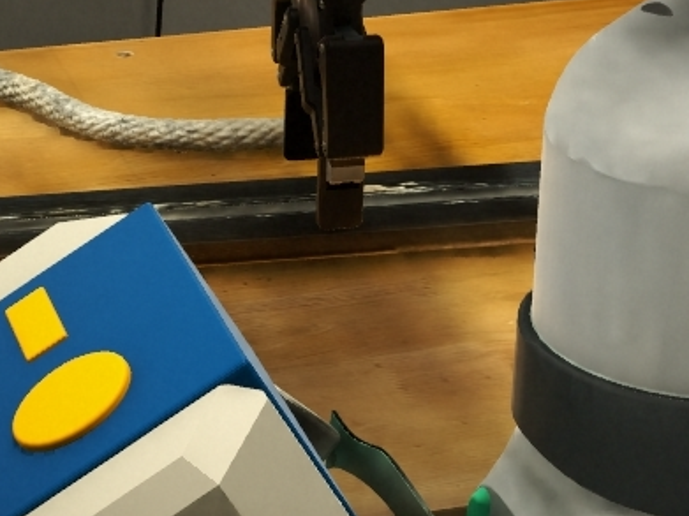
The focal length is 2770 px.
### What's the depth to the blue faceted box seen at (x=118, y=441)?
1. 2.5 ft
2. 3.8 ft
1. 2.5 ft

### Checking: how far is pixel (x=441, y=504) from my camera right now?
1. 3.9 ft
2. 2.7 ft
1. 3.9 ft

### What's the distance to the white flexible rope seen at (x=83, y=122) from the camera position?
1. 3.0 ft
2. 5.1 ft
2. 5.1 ft

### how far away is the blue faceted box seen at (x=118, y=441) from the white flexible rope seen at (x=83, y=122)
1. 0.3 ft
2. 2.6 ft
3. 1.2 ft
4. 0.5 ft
2. 2.6 ft

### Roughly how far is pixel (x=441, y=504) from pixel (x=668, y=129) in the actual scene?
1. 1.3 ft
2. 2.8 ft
1. 1.3 ft

